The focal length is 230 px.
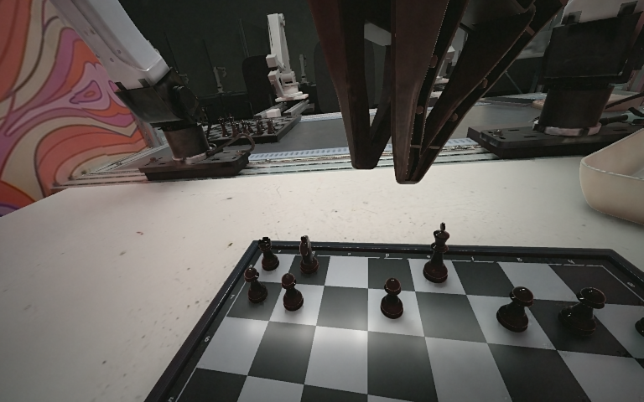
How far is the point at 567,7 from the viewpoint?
0.26 meters

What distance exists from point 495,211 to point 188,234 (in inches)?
12.70

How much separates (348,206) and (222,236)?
14.1 centimetres

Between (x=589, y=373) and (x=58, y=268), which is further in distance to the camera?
(x=58, y=268)

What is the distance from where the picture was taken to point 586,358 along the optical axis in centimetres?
9.8

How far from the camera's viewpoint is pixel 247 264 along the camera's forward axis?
172 mm

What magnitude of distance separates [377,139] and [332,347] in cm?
10.6

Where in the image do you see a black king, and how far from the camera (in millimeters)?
(435, 270), 137 millimeters

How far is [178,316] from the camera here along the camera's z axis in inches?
6.46

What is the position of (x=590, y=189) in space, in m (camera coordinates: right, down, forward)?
(0.240, -0.010, 0.206)

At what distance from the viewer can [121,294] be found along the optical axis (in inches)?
7.42

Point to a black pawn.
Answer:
[257,295]

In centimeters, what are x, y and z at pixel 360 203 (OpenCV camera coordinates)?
(4.6, 0.3, 27.0)

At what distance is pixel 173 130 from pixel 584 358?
1.641 ft

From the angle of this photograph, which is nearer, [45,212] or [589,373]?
[589,373]

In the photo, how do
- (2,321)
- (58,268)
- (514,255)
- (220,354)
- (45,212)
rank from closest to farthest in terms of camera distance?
(220,354) < (514,255) < (2,321) < (58,268) < (45,212)

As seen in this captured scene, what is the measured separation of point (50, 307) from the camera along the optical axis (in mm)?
184

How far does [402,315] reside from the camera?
124 mm

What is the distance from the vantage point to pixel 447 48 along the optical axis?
69 millimetres
